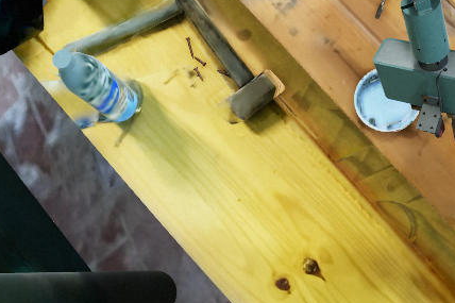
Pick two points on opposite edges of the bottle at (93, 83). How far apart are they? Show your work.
Physical size ≈ 6.3 cm
Edge pixels: (81, 98), (107, 67)
Apparent size = √((107 - 81)² + (98 - 67)²) = 40 px
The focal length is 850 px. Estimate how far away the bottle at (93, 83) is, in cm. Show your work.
Depth = focal length · physical size / apparent size = 850 · 6.3 / 40 = 133.9 cm
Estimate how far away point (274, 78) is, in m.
1.403
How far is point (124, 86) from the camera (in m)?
1.416
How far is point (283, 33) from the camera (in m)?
1.309
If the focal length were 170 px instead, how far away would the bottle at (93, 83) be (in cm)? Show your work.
Depth = focal length · physical size / apparent size = 170 · 6.3 / 40 = 26.8 cm
